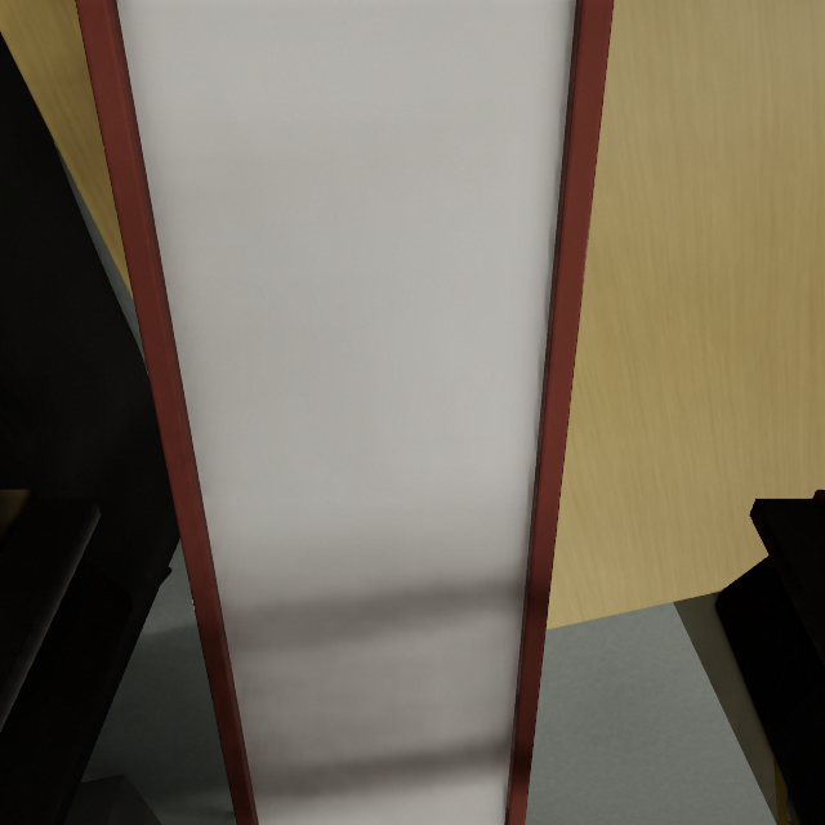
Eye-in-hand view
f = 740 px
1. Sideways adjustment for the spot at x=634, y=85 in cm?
right 8.5cm
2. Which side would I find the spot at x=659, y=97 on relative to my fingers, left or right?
right
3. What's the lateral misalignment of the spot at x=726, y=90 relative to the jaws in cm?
right 12.2cm
